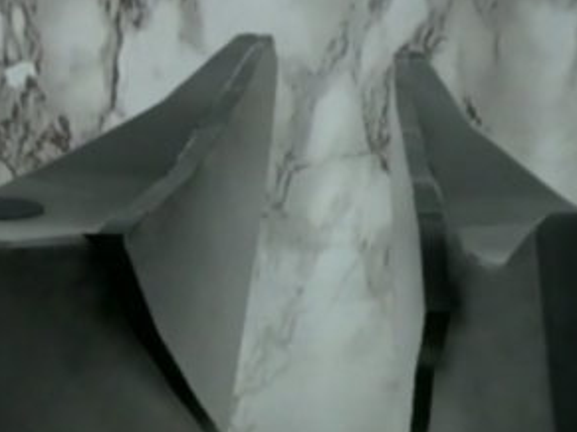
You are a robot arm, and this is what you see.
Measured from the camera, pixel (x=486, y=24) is 204 mm away.
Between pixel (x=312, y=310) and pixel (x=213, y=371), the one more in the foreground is pixel (x=213, y=371).
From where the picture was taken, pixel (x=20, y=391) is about 58 mm away.
